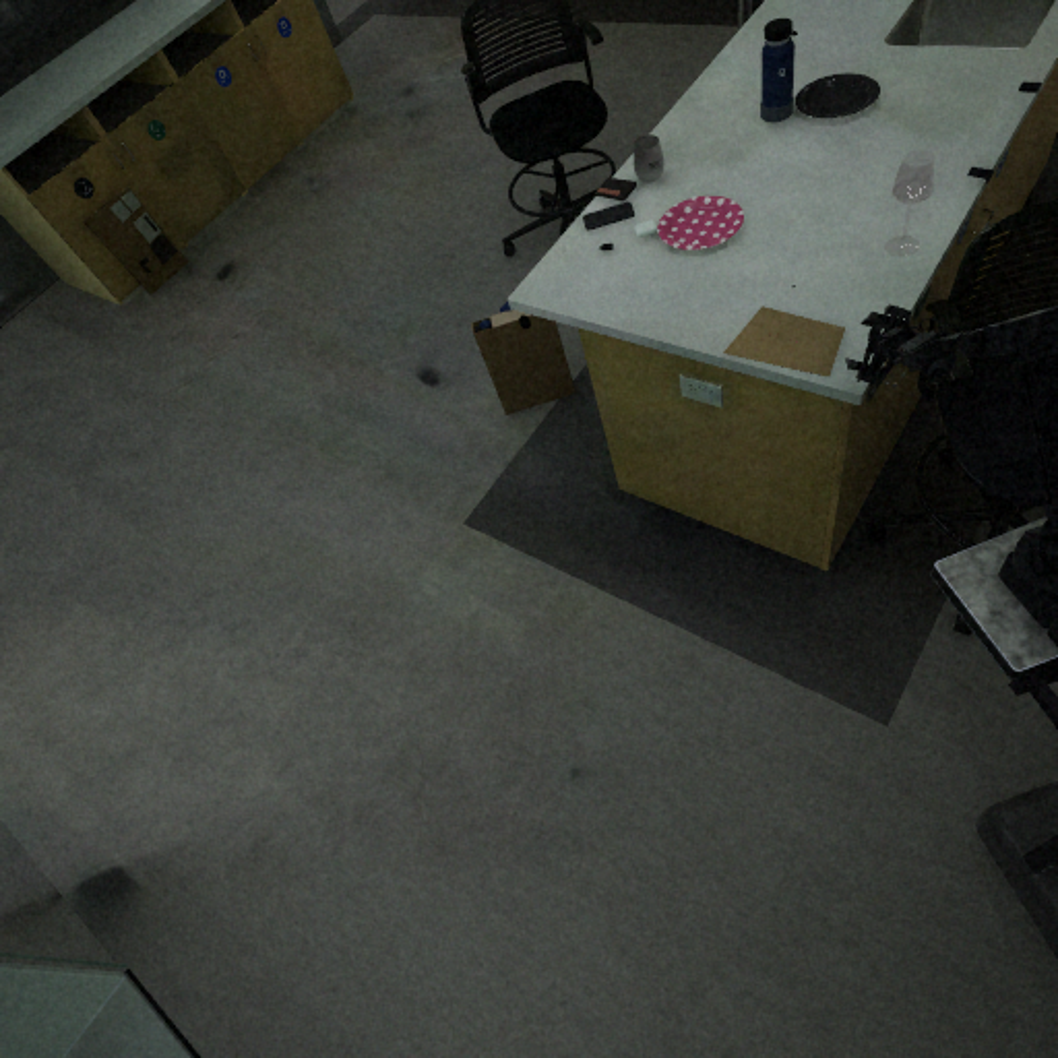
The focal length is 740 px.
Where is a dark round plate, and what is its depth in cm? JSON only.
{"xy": [833, 100], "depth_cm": 214.2}
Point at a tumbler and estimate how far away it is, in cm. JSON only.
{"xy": [649, 149], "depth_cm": 205.7}
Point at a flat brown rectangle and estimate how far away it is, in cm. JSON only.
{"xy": [767, 331], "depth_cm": 171.3}
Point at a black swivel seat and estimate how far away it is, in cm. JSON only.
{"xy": [554, 151], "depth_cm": 303.5}
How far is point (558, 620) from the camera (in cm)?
248.1
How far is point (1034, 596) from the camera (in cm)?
107.1
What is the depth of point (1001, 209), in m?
2.384
